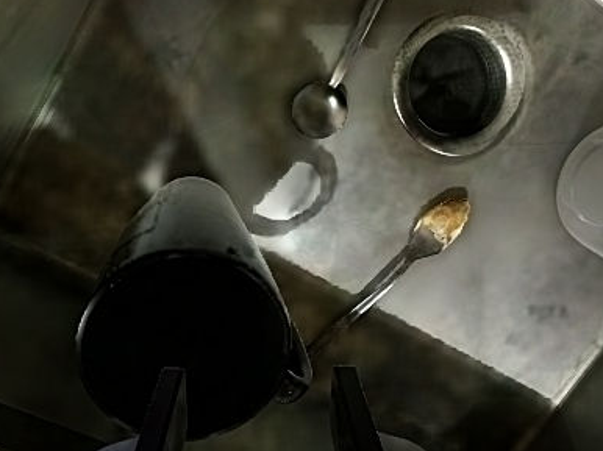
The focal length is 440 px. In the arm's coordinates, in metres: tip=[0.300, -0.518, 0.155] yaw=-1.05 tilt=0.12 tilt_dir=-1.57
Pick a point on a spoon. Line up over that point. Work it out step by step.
Spoon: pixel (324, 103)
Going straight down, the gripper lands at: (231, 217)
Error right in the image ≈ 0.072 m
Error up in the image ≈ 0.072 m
Image right, in the arm's axes = (cos(yaw), sin(yaw)) = (cos(-1.05), sin(-1.05)) = (0.498, -0.867)
Image up, in the arm's axes = (-sin(yaw), cos(yaw)) = (0.867, 0.498)
Move = error right × image right + error up × image up = 0.072 × (0.498, -0.867) + 0.072 × (0.867, 0.498) = (0.098, -0.027) m
Goal = tip + move = (0.300, -0.518) + (0.098, -0.027) = (0.398, -0.545) m
Length of the move = √(0.098² + (-0.027)²) = 0.102 m
Lined up to begin with (within 0.02 m)? 0.102 ≥ 0.02, so no
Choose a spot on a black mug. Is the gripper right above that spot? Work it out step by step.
Black mug: pixel (185, 266)
Going straight down, the gripper lands at: (231, 217)
Error right in the image ≈ -0.032 m
Error up in the image ≈ -0.040 m
Image right, in the arm's axes = (cos(yaw), sin(yaw)) = (cos(-1.05), sin(-1.05)) = (0.498, -0.867)
Image up, in the arm's axes = (-sin(yaw), cos(yaw)) = (0.867, 0.498)
Move = error right × image right + error up × image up = -0.032 × (0.498, -0.867) + (-0.040) × (0.867, 0.498) = (-0.051, 0.008) m
Goal = tip + move = (0.300, -0.518) + (-0.051, 0.008) = (0.249, -0.510) m
Length of the move = √((-0.051)² + 0.008²) = 0.052 m
Lined up (within 0.02 m)? 0.052 ≥ 0.02, so no
